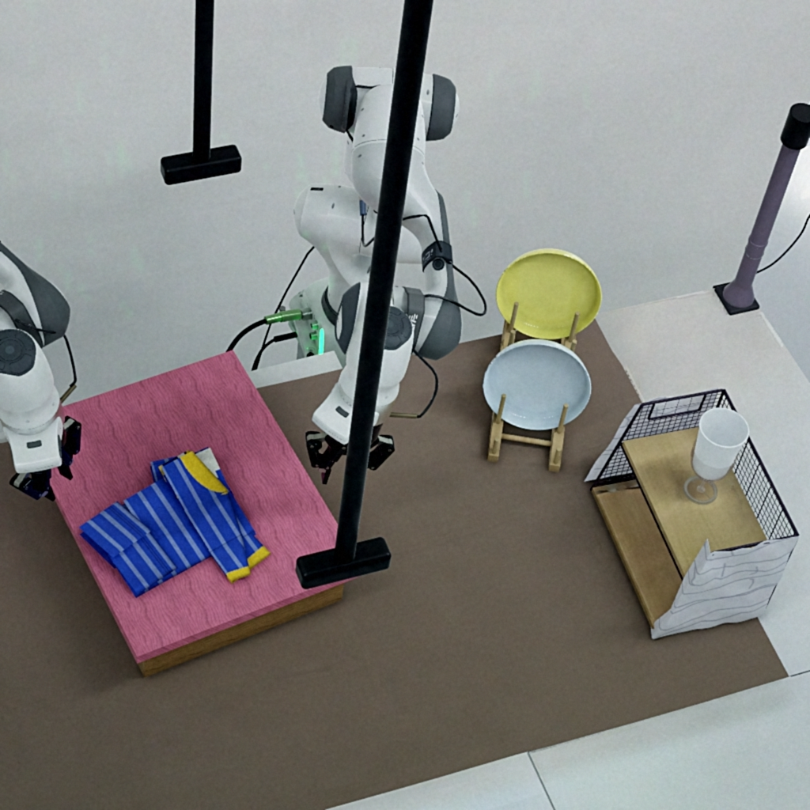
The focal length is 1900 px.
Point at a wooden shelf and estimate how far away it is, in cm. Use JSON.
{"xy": [695, 554], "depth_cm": 301.0}
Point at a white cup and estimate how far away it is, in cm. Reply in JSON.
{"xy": [728, 441], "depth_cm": 302.1}
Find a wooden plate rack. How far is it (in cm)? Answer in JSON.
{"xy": [493, 457], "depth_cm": 325.0}
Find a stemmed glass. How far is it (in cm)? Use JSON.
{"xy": [703, 484], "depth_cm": 307.1}
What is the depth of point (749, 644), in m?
3.08
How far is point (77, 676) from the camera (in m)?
2.92
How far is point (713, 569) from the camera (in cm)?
293.4
